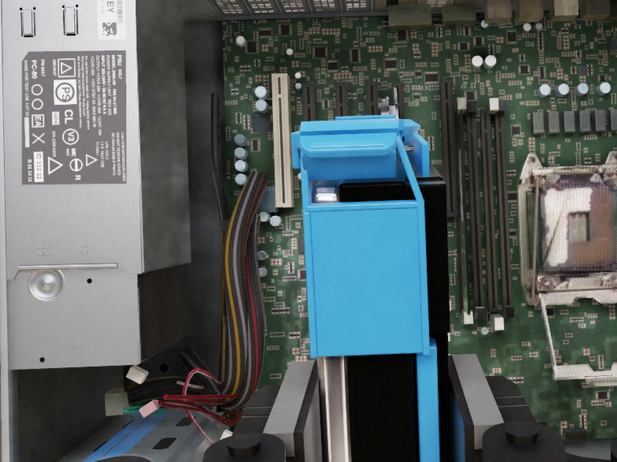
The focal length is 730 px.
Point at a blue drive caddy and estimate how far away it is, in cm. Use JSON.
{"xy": [367, 168], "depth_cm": 12.3}
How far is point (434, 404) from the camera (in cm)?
13.1
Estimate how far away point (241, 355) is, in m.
0.419
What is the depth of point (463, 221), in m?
0.469
